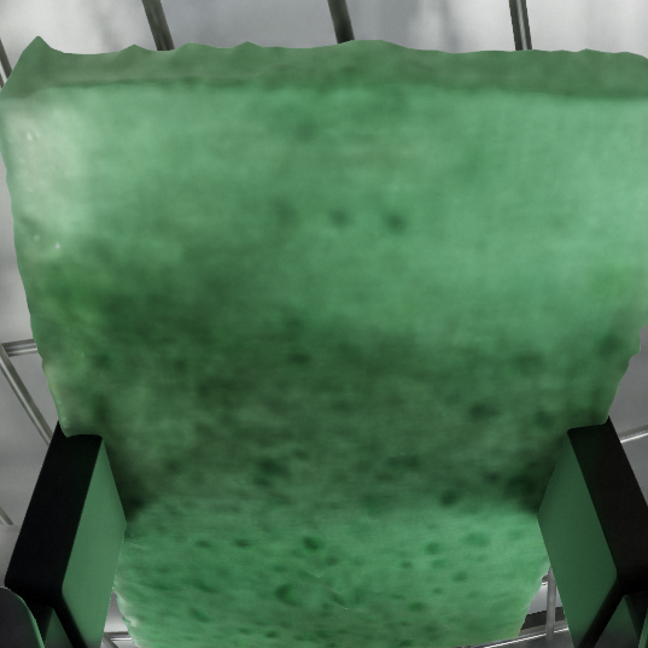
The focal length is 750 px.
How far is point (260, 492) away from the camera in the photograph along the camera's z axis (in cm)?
10.7

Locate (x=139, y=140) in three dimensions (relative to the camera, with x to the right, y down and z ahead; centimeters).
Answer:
(-1.9, -1.8, 7.2)

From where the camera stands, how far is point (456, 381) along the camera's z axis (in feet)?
0.31

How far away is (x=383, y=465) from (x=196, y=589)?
4.5 cm

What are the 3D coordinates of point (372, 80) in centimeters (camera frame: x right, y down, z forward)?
(0.5, -2.4, 7.0)

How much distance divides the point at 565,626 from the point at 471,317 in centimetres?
18.7

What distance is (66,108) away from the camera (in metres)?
0.07

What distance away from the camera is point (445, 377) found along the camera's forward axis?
0.305 ft

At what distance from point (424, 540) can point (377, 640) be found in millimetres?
36

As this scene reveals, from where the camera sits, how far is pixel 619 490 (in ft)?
0.30

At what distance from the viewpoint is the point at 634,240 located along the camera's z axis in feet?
0.27

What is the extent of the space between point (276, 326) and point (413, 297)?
1.6 centimetres

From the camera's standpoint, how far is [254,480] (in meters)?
0.10

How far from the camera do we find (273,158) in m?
0.07
